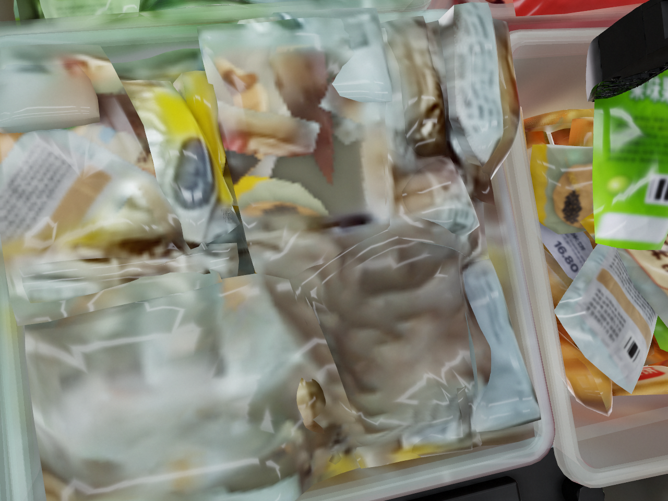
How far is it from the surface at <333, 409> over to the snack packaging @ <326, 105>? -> 17.3 centimetres
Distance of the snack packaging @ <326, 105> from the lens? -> 30.3 centimetres
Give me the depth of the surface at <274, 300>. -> 29.3 centimetres
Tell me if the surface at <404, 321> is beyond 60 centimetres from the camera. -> no
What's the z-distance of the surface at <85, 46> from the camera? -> 29.1 centimetres
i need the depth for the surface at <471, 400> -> 31.1 centimetres
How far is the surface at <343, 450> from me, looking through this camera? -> 30.9 centimetres
